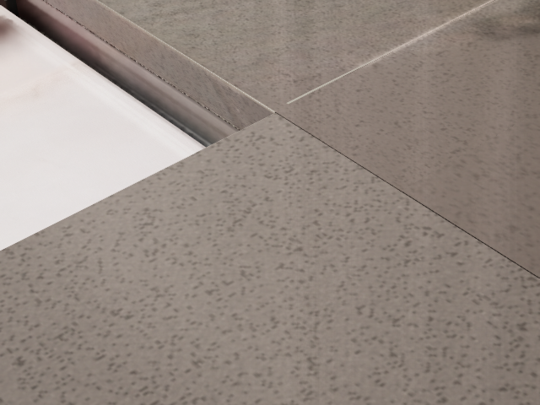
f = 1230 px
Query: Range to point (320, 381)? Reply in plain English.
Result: Approximately 74.1cm.
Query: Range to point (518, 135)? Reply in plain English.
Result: Approximately 93.5cm.
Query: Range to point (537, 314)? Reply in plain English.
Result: Approximately 77.9cm.
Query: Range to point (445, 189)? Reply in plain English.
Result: Approximately 88.5cm.
